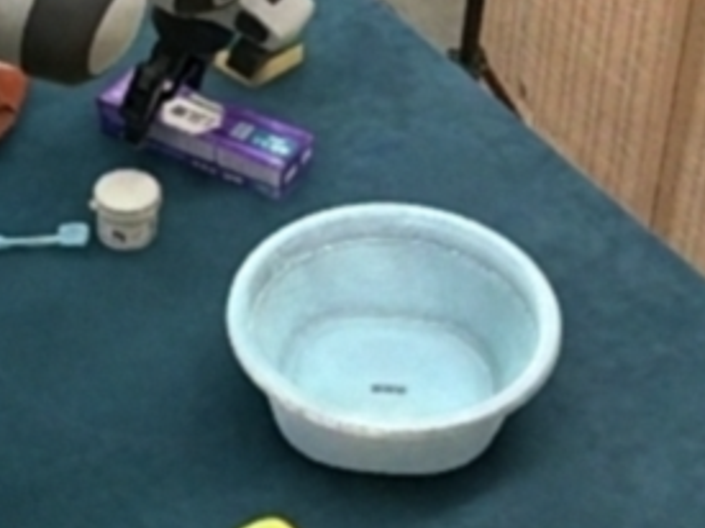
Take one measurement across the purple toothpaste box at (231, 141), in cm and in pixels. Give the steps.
Actual size ≈ 6.9 cm
Edge pixels: (218, 178), (245, 107)
Apparent size = √((245 - 218)² + (178 - 107)²) = 76 px
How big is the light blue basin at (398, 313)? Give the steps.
Actual size ≈ 25.4 cm
Edge pixels: (230, 338), (561, 338)
Apparent size = 561 - 230 = 331 px
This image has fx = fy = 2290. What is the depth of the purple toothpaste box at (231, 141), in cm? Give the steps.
Depth = focal length × actual size / apparent size = 2290 × 6.9 / 76 = 207.9 cm
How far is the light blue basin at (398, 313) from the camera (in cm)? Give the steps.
Depth = focal length × actual size / apparent size = 2290 × 25.4 / 331 = 175.7 cm
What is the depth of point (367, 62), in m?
2.18
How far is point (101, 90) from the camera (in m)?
2.10
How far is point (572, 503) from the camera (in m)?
1.77
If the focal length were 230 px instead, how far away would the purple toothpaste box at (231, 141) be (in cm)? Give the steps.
Depth = focal length × actual size / apparent size = 230 × 6.9 / 76 = 20.9 cm
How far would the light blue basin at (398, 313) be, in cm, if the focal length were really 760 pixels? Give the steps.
Depth = focal length × actual size / apparent size = 760 × 25.4 / 331 = 58.3 cm
